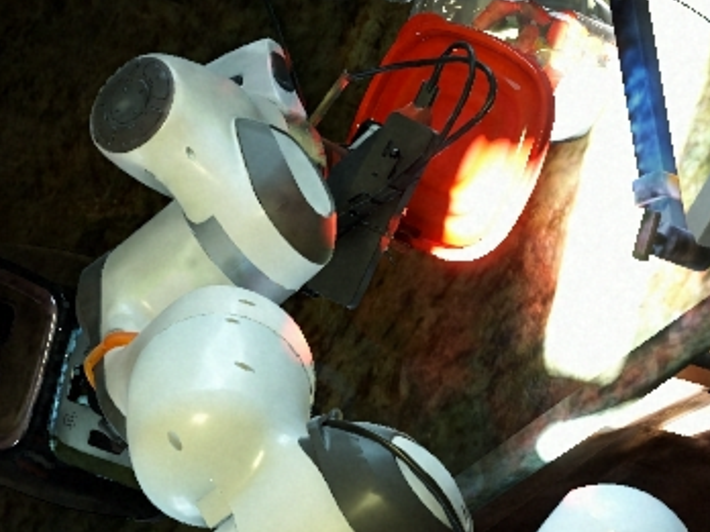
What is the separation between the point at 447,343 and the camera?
3.425 meters

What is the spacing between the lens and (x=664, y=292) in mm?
3316

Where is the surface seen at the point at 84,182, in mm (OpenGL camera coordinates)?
(-213, 66, -3671)

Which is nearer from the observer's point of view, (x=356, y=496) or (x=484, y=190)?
(x=356, y=496)

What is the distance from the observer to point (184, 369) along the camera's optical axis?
271.6 cm

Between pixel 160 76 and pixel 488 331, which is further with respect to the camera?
pixel 488 331

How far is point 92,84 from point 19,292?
294 millimetres

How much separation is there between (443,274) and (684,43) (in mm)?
256

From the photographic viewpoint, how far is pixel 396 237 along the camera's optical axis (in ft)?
10.849

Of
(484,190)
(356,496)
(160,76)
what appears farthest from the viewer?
(484,190)

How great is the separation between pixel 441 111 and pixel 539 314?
176 millimetres

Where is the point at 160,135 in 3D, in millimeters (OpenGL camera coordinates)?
(-125, 84, -2992)

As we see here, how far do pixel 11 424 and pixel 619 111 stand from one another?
0.503 m

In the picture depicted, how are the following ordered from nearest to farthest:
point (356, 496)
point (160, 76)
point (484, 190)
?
point (356, 496) < point (160, 76) < point (484, 190)

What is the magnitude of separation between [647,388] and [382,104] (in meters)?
0.278

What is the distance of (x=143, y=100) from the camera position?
300.5 centimetres

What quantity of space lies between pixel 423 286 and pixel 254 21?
0.282 meters

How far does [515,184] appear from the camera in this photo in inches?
128.70

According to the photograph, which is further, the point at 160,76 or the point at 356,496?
the point at 160,76

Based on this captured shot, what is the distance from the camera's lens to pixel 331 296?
3110mm

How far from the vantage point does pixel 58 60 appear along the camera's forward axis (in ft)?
12.177

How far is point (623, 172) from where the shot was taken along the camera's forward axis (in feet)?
11.014

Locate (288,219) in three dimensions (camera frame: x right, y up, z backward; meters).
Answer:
(-0.043, 0.030, -2.986)
